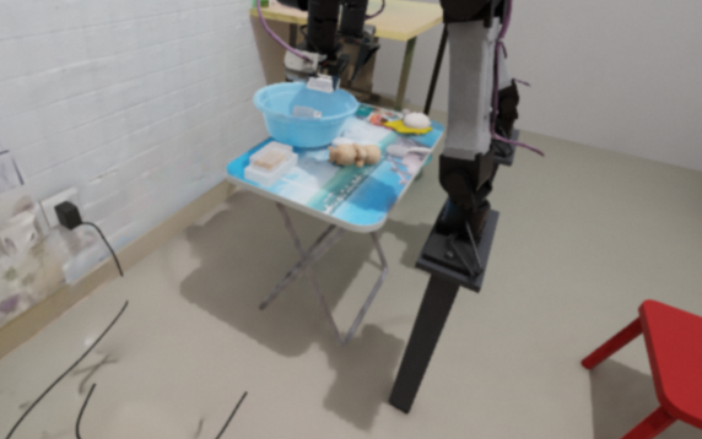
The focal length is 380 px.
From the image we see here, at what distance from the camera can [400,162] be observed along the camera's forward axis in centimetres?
91.0

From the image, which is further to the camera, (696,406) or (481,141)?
(696,406)

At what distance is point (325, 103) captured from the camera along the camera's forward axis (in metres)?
1.010

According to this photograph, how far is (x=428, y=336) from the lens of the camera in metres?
0.827

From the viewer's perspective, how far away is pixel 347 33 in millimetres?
824

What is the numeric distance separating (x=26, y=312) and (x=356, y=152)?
3.153 ft

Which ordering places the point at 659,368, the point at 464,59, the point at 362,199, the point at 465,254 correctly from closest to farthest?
the point at 464,59
the point at 465,254
the point at 362,199
the point at 659,368

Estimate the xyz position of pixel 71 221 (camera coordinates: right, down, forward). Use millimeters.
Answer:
(-729, -3, 885)

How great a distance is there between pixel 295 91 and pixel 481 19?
61.1cm

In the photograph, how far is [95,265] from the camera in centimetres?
107.3

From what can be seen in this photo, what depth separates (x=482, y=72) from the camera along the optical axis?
533 mm

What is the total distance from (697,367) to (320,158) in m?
0.864

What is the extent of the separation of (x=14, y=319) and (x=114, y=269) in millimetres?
287

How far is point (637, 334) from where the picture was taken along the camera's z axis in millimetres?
1060

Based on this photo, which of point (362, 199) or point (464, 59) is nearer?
point (464, 59)

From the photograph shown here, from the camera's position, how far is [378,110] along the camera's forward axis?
116.0 centimetres

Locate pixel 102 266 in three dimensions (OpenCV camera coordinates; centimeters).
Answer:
(-78.1, 13.6, 109.0)

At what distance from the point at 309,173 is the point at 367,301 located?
56.3cm

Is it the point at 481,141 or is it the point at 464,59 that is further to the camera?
the point at 481,141

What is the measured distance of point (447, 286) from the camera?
0.739 meters

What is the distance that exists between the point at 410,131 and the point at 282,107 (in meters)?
0.352

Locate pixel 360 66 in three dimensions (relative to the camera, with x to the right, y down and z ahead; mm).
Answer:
(9, -367, 861)

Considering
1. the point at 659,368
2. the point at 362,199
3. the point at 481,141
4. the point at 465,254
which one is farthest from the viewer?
the point at 659,368
